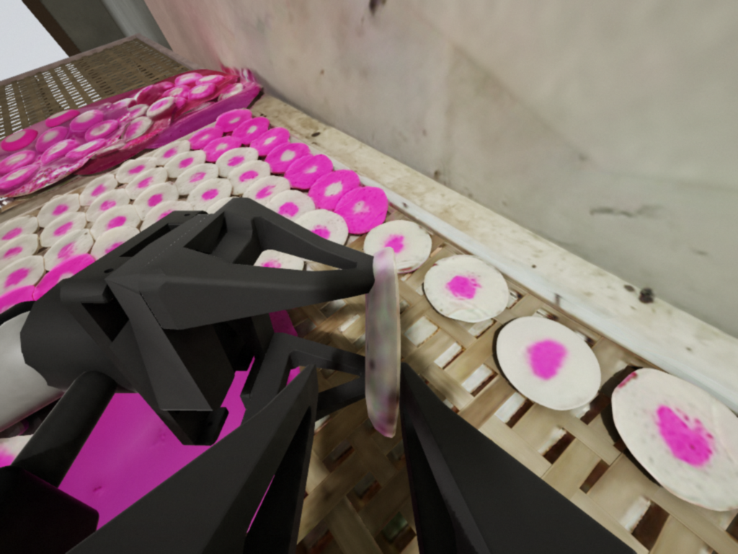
The z-distance from the camera to the woven tray near (72, 102) is 35.6 inches.
Relative to the camera, the spot at (679, 381) sits at a depth of 8.5 inches.
Between the cracker near (281, 157) and the spot at (505, 364), the one lying at greater depth is the cracker near (281, 157).
The spot at (318, 298) has a depth from the camera of 3.9 inches.
The camera sees the spot at (201, 208) at a depth of 17.0 inches.
